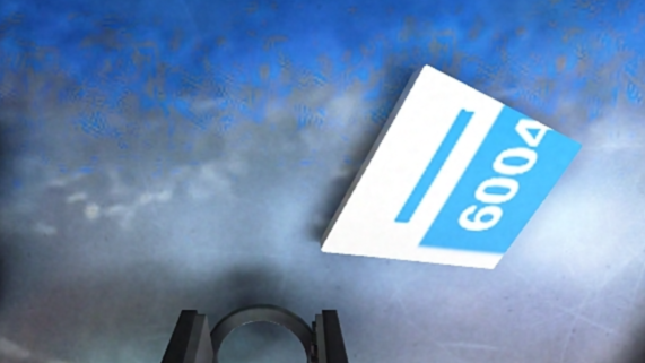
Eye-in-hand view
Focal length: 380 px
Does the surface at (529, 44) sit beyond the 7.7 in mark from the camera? No
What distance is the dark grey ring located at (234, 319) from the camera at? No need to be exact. 5 in
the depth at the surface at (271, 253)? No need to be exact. 6 in
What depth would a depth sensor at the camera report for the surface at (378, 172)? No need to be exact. 5 in
